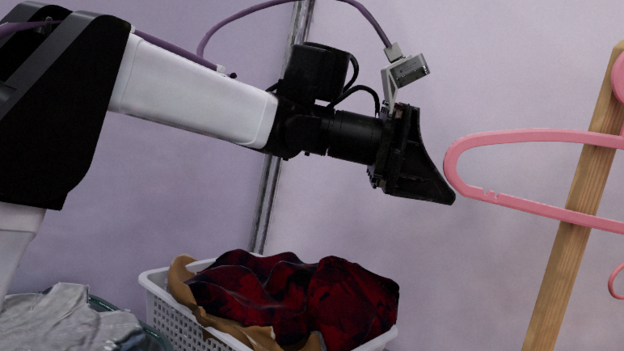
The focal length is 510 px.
### What's the length of the vector from the wooden clothes rack @ (575, 237) to the spot at pixel (322, 274)?
339 mm

### The spot at pixel (322, 274) is how far from the camera?
721 mm

### Kindly provide the distance between the spot at pixel (103, 323) and the spot at pixel (75, 94).
437 mm

### How much farther into the scene does the wooden clothes rack @ (575, 237) lie than the spot at pixel (10, 154)?
341 mm

### i need the depth for the spot at pixel (25, 296)
699 mm

### How distant is the spot at pixel (10, 154) from the spot at pixel (25, 296)?
488 mm

